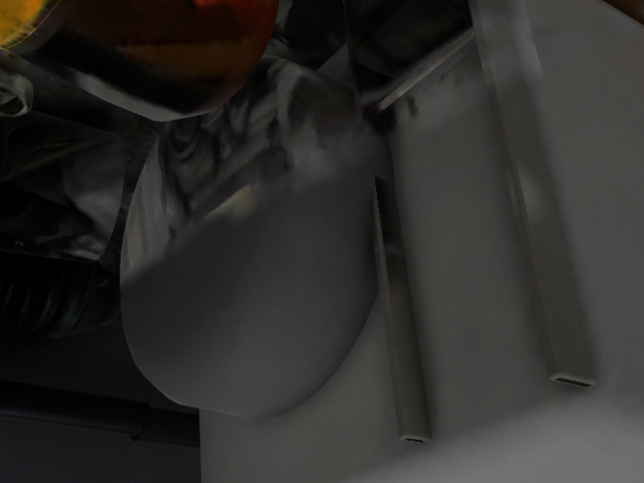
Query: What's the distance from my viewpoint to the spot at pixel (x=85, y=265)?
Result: 70.0 centimetres
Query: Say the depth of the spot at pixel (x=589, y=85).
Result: 49.2 centimetres
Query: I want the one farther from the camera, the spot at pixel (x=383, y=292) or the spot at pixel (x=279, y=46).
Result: The spot at pixel (x=279, y=46)
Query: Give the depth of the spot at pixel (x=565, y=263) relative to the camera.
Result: 39.9 centimetres
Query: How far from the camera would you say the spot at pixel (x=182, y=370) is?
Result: 50.6 centimetres
